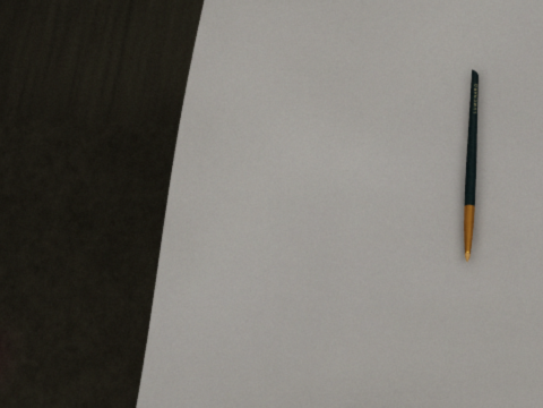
Q: I'm checking: point (186, 362) further than 60 inches from the camera?
A: no
Q: What's the z-distance of point (428, 398) from the camera, in inches? Number only.
A: 39
Q: What is the distance between the camera and point (315, 286), in inches? Number only.
A: 41
Q: How far into the scene is point (431, 169), counting from the camera, in inches? Number only.
A: 42
